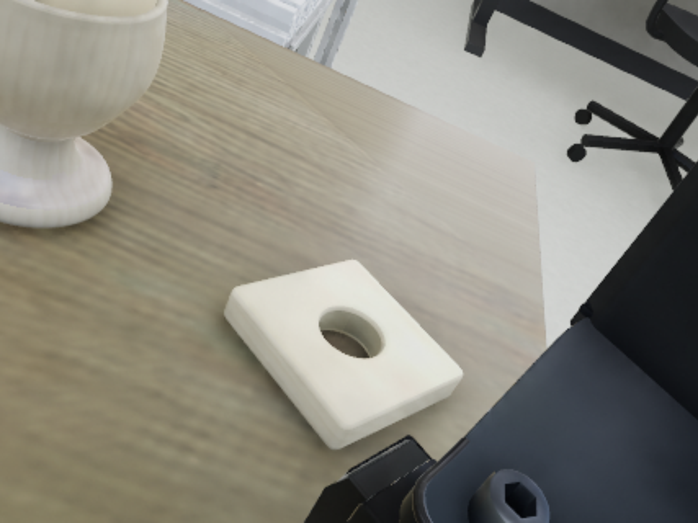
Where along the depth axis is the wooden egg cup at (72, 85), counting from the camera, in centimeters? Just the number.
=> 15.7
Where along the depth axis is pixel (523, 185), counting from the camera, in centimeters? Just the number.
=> 31.3
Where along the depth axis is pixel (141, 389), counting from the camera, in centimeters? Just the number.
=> 15.9
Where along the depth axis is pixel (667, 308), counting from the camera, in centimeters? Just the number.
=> 7.5
